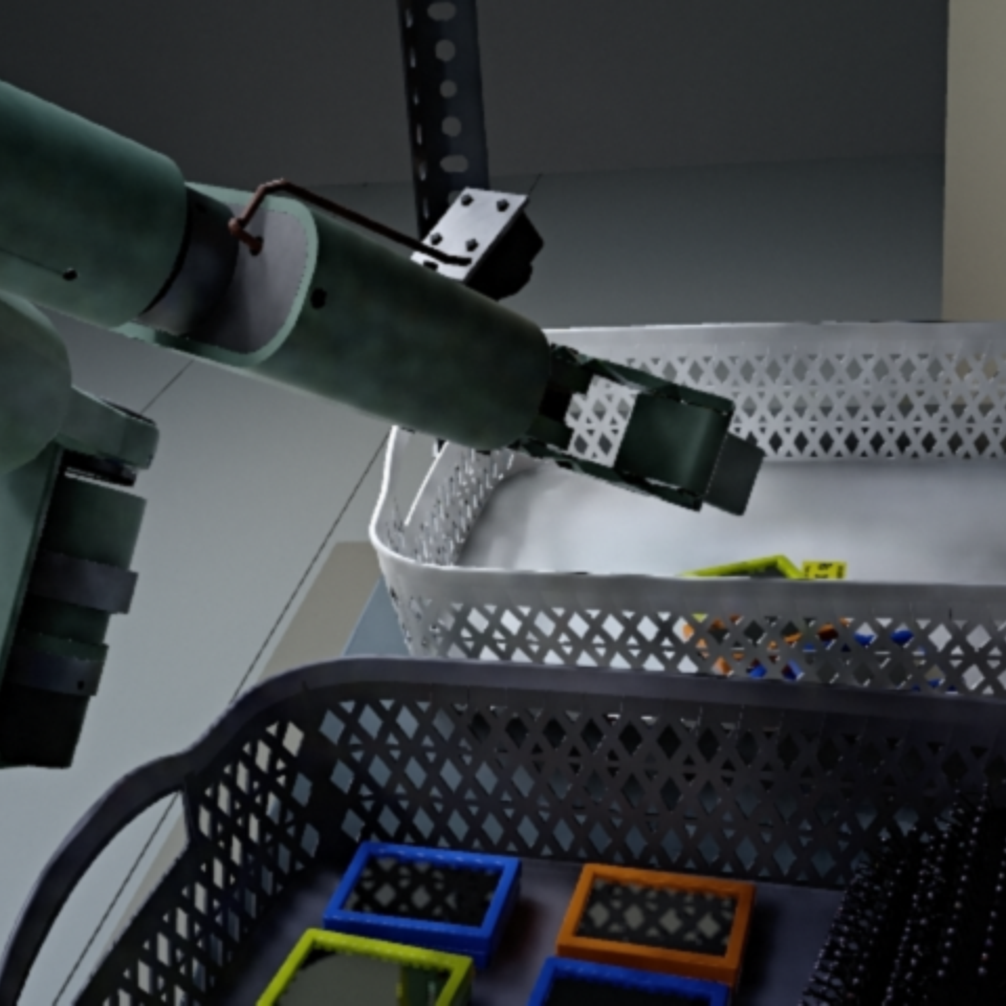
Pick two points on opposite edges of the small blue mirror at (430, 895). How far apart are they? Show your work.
Real size ≈ 5.3 cm
Endpoints: (339, 884), (509, 906)
Size in pixels = √((509 − 339)² + (906 − 884)²) = 171 px
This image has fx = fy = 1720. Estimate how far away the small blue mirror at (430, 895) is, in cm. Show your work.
Depth = focal length × real size / size in pixels = 1720 × 5.3 / 171 = 53.3 cm
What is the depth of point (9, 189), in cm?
38.8
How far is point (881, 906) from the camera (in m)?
0.487
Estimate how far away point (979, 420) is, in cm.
79.5
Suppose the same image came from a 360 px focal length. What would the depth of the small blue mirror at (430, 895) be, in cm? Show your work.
Depth = focal length × real size / size in pixels = 360 × 5.3 / 171 = 11.2 cm
